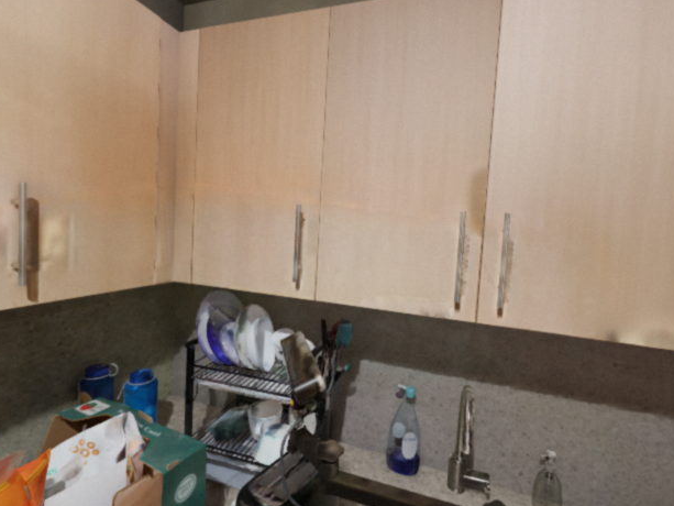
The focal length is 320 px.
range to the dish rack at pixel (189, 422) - 41.6 in
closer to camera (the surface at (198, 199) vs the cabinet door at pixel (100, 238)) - the cabinet door at pixel (100, 238)
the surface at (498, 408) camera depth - 39.8 in
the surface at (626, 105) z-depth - 24.1 in
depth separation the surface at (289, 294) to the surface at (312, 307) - 12.2 in
